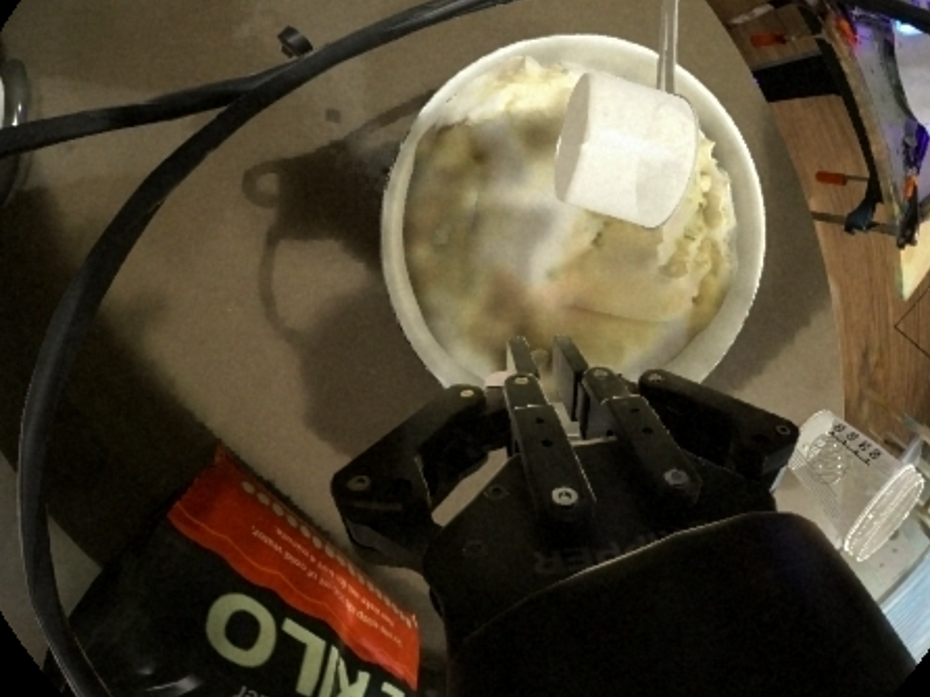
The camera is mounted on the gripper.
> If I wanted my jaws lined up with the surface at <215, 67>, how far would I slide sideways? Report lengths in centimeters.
18.2 left
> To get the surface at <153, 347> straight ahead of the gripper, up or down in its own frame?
down
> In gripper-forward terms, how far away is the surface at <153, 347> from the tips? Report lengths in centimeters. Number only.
4.9
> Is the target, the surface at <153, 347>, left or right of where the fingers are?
left
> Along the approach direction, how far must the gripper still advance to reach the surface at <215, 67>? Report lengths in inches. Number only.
2.0
